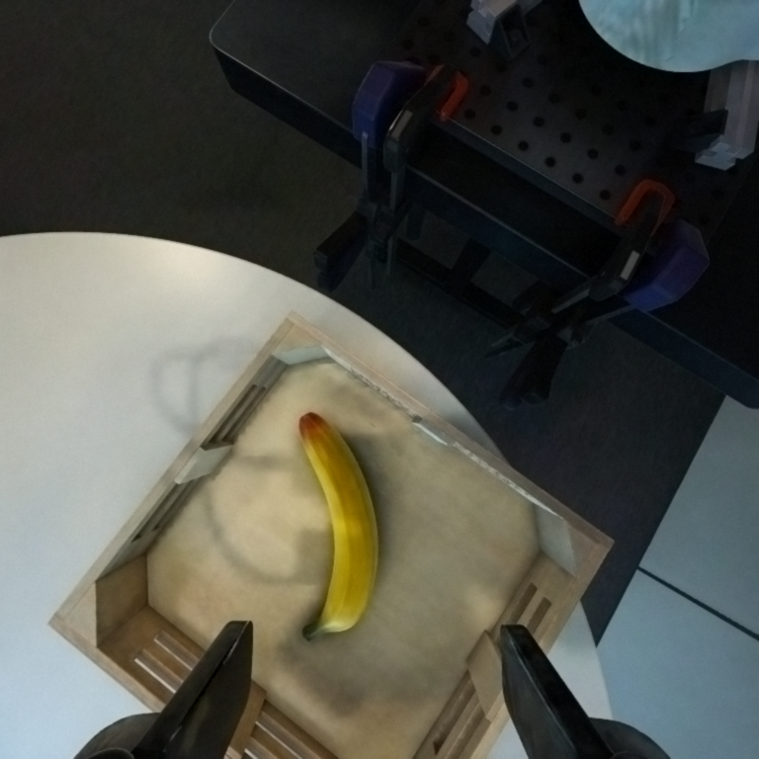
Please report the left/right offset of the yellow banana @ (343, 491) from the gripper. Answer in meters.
Around 0.027 m to the left.
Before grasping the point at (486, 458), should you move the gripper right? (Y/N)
Y
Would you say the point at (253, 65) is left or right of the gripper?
For the point at (253, 65), it's left.
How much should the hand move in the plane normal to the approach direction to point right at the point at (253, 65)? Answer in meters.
The gripper should go 0.108 m to the left and 0.372 m up.
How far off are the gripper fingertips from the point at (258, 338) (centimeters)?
Around 25.7 cm to the point at (258, 338).
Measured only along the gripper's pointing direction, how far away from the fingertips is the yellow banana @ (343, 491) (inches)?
It's 5.6 in.
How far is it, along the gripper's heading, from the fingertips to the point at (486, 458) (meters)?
It's 0.129 m.
